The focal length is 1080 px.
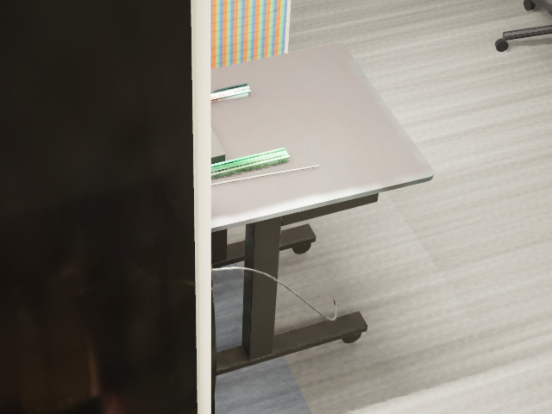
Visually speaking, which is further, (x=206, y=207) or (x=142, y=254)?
(x=142, y=254)

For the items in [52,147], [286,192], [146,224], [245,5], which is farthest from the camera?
[245,5]

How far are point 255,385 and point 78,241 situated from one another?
1.502 m

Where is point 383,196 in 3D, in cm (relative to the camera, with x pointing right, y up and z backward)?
(40.1, 4.0, -404.0)

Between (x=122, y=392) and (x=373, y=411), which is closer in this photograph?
(x=122, y=392)

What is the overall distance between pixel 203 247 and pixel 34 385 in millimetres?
532

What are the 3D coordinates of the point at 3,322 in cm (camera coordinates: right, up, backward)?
(-52.5, -22.1, -207.7)

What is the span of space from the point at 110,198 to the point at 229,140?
99.9cm

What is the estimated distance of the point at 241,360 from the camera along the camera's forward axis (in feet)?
10.988

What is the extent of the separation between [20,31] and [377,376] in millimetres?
2096

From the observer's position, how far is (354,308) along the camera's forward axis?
3649mm

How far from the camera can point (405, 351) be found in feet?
11.576

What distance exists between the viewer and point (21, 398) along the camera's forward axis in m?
2.259

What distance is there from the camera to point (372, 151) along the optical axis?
116.14 inches

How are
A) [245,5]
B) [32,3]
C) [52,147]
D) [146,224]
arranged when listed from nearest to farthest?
[32,3] → [52,147] → [146,224] → [245,5]

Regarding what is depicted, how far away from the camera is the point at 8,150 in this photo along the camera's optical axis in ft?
5.897

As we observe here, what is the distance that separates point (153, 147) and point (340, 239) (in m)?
1.974

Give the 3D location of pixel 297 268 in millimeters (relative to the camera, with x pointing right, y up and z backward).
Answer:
(77, -215, -3765)

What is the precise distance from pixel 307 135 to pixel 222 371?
0.824 meters

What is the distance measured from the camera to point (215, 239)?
3.549 meters

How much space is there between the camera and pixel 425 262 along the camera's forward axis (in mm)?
3810

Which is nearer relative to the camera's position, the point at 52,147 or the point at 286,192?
the point at 52,147

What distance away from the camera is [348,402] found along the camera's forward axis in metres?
3.377
